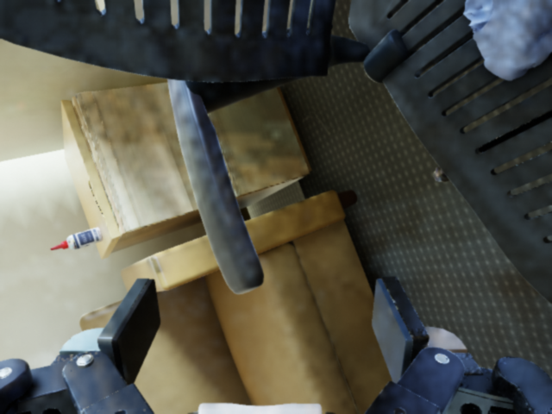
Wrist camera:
For this image, is the white bottle at (87, 237) less than 50 cm away from the camera? Return a boolean.
false

Quick one: depth of the black chair at (197, 72) in centimetres?
31.0 cm

For this image, is the spot at pixel (50, 321) less than 100 cm away from the camera? Return a boolean.
false

Work out how far the spot at pixel (398, 51) is from the camera's viewpoint. I need it in centimetres.
40.0 cm

What's the camera's distance to the spot at pixel (442, 405) in centimetres?
9.0 cm

